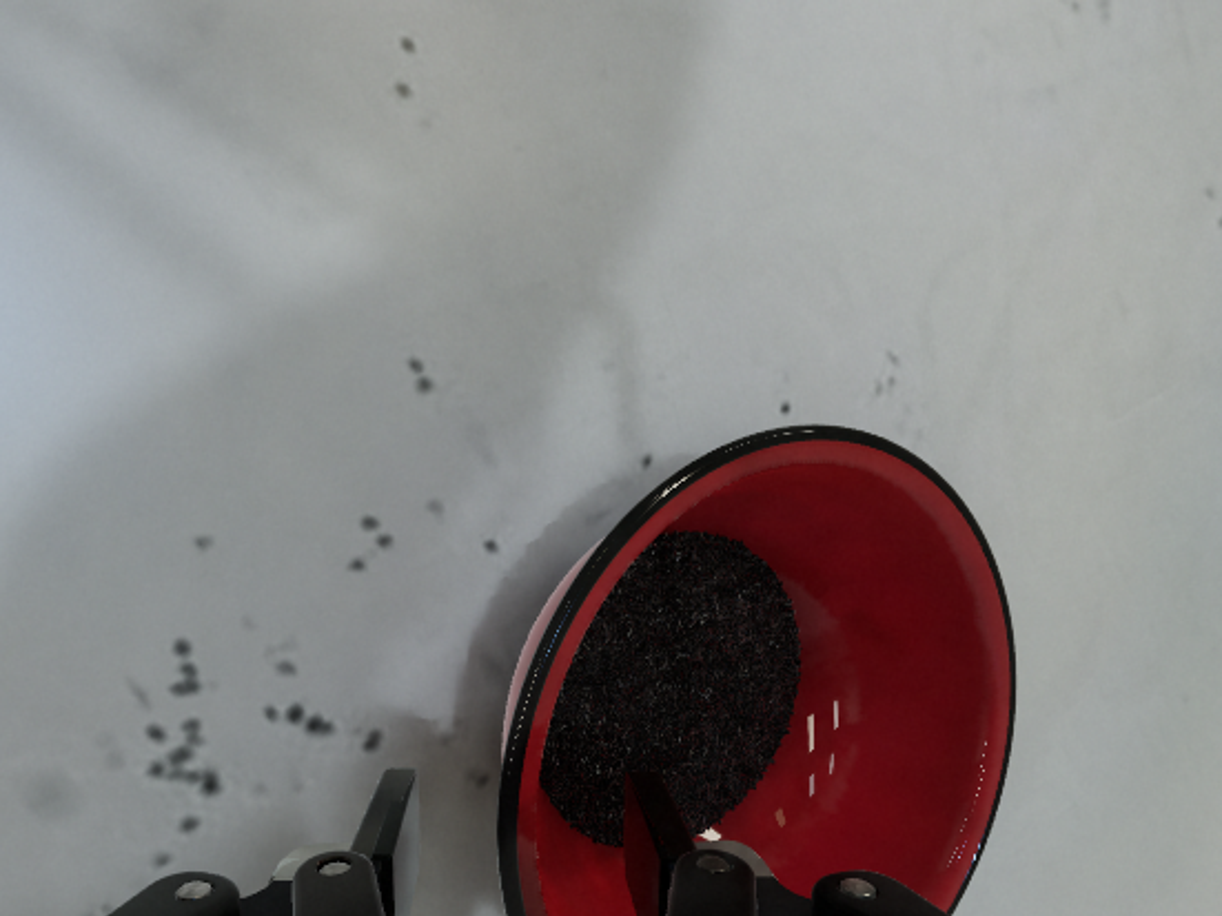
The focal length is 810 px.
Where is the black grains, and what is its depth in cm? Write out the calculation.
Pixel: (717, 688)
Edge pixels: (699, 720), (738, 643)
Span in the image = √((738 − 699)² + (720 − 643)²) = 86 px
Actual span ≈ 2.5 cm
Distance from the camera = focal length × actual span ÷ span in the image = 810 × 2.5 ÷ 86 = 23.5 cm
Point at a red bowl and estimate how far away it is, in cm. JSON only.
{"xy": [928, 637], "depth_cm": 23.0}
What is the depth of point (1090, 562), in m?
0.336
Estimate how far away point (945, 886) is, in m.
0.220
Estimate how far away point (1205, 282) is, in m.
0.353
